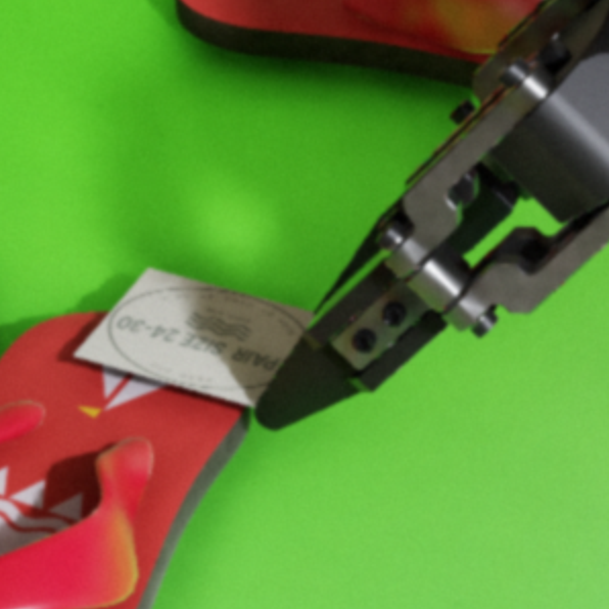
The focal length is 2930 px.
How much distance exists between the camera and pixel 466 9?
0.76 metres

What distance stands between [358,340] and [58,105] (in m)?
0.18

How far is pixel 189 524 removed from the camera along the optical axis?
66.7 cm

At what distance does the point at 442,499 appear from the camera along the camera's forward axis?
26.45 inches

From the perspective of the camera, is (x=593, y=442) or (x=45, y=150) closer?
(x=593, y=442)

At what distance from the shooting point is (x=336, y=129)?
775 millimetres

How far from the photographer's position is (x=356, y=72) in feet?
2.60

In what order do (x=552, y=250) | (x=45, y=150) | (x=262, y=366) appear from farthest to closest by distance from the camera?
(x=45, y=150) → (x=262, y=366) → (x=552, y=250)

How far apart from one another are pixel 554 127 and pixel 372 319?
0.07 metres

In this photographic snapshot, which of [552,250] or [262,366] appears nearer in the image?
[552,250]

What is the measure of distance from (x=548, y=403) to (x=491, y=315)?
8.4 cm

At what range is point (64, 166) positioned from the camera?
0.77 metres

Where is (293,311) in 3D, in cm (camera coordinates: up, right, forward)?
(-0.2, -0.3, 70.7)

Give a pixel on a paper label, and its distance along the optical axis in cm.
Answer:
(176, 317), 69.8 cm

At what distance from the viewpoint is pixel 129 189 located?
2.487 feet

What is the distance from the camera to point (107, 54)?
2.631ft

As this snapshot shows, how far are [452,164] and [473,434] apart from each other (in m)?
0.10

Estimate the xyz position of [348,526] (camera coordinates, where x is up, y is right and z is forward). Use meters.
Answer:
(-0.051, 0.010, 0.666)
